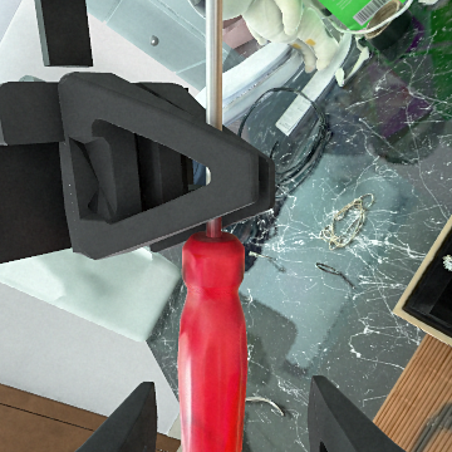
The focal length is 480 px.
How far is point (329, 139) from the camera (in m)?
0.494
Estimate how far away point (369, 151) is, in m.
0.428
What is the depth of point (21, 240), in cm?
19.0
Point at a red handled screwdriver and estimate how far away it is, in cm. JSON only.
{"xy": [205, 251], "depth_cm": 15.4}
